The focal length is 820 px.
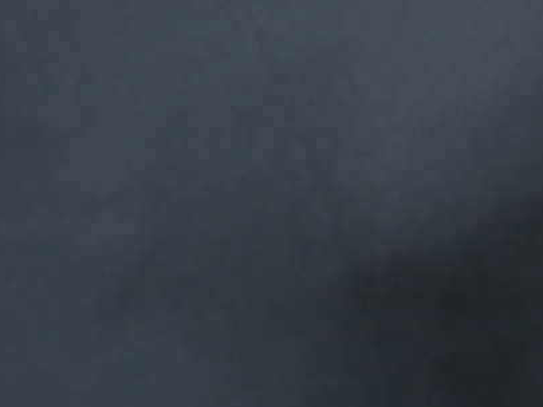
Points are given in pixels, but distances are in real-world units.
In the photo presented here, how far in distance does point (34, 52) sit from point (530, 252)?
0.666 feet

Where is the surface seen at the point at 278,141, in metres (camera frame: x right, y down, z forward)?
(0.002, -0.024, 0.310)

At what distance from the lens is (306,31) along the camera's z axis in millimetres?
303

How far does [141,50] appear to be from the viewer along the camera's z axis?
0.306 meters

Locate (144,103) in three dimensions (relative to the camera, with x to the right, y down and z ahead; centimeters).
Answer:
(-4.8, -3.8, 30.9)

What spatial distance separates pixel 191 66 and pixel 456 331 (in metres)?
0.144

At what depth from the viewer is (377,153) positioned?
12.20 inches

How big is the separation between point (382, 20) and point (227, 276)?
11.4cm

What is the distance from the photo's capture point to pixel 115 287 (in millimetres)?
321

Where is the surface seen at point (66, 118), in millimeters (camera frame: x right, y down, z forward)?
(-79, -33, 311)

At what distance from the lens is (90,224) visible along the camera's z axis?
1.041ft

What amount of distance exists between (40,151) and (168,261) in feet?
0.213

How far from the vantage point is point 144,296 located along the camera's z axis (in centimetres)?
32.1

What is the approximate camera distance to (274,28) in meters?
0.303

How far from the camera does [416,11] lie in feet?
0.988

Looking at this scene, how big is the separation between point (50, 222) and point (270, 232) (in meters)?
0.086

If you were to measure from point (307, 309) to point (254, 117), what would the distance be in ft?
0.255

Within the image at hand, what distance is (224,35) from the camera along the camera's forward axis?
304 mm
